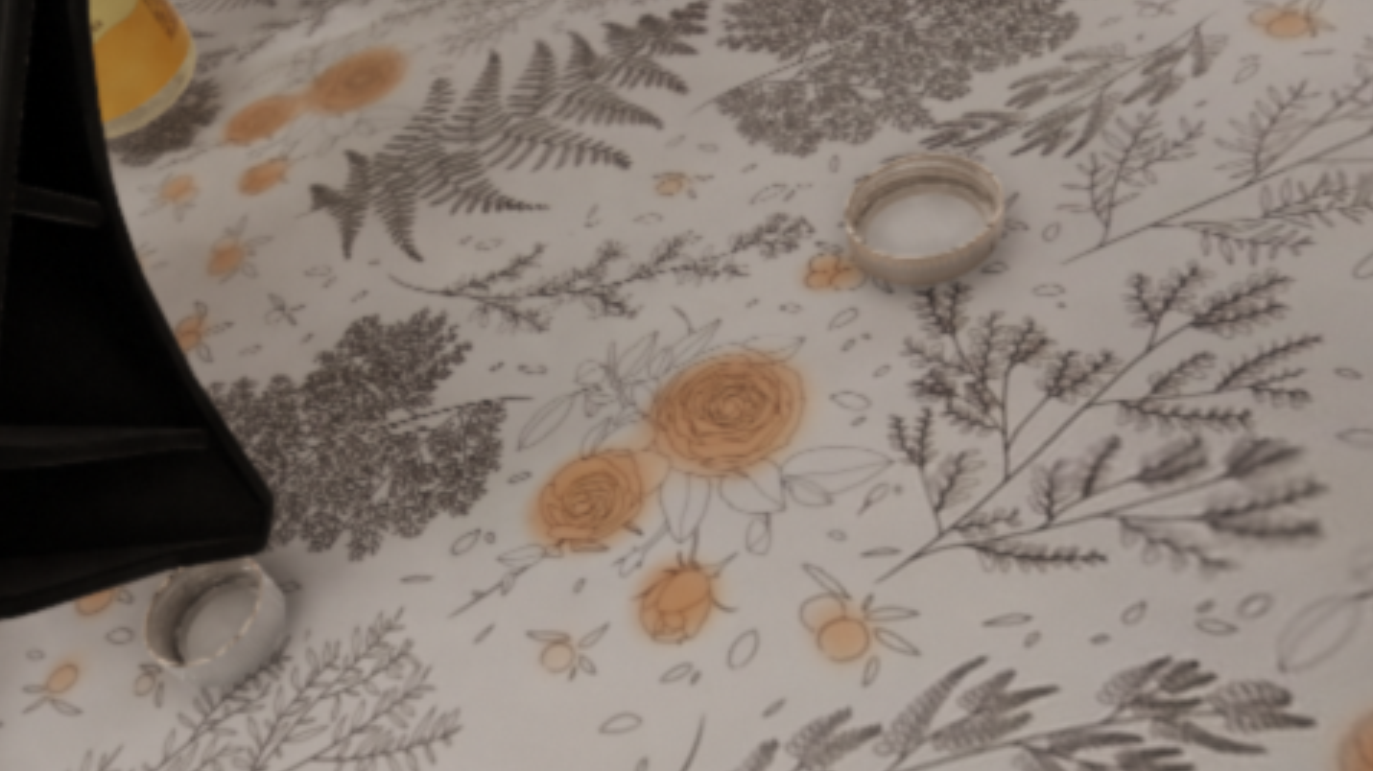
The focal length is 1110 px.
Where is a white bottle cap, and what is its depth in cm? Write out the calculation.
Position in the image: (228, 599)
Edge pixels: (167, 668), (262, 572)
Apparent size = sqrt((262 - 167)^2 + (668 - 572)^2) = 135 px
True size: about 3.2 cm
Distance from the camera = focal length * true size / apparent size = 1110 * 3.2 / 135 = 26.3 cm
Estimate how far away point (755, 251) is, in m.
0.32
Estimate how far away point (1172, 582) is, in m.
0.23
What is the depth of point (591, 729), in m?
0.24
